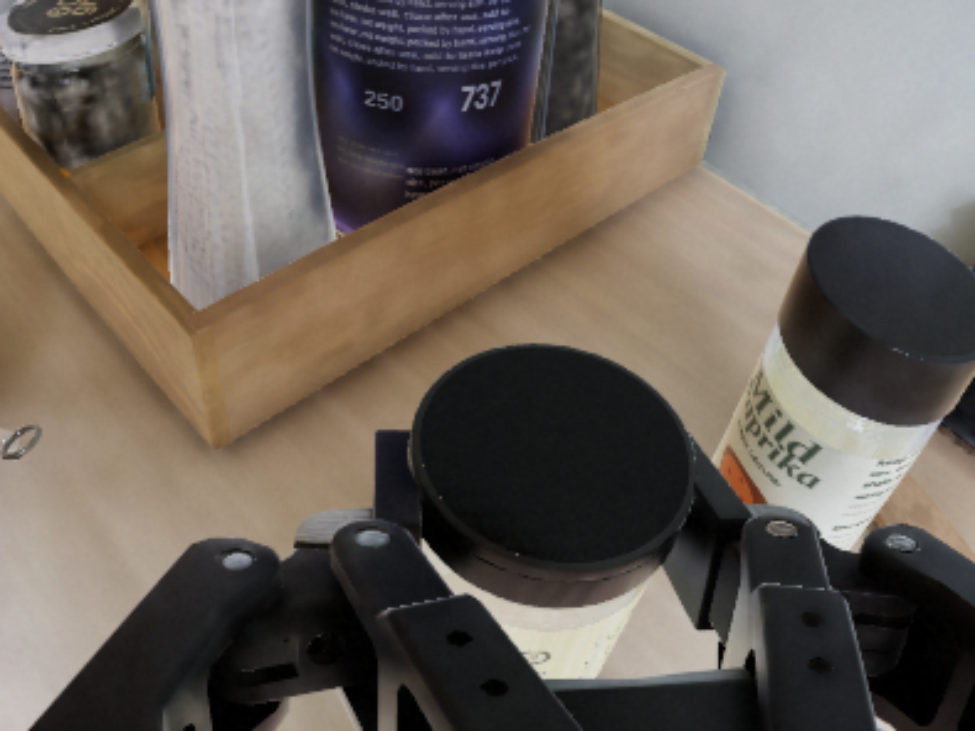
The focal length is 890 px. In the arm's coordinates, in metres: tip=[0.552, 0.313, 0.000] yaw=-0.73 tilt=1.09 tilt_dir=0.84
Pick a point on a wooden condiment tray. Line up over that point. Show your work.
Wooden condiment tray: pixel (223, 381)
Going straight down, the gripper lands at: (497, 601)
Error right in the picture ≈ -0.074 m
Error up in the picture ≈ 0.071 m
Picture right, in the arm's axes = (cos(yaw), sin(yaw)) = (cos(-0.73), sin(-0.73)) = (0.745, -0.667)
Picture up, in the arm's axes = (-sin(yaw), cos(yaw)) = (0.667, 0.745)
Move = error right × picture right + error up × picture up = -0.074 × (0.745, -0.667) + 0.071 × (0.667, 0.745) = (-0.008, 0.102) m
Goal = tip + move = (0.552, 0.313) + (-0.008, 0.102) = (0.544, 0.415) m
Distance to move = √((-0.008)² + 0.102²) = 0.102 m
Lined up to begin with (within 0.02 m)? 0.102 ≥ 0.02, so no
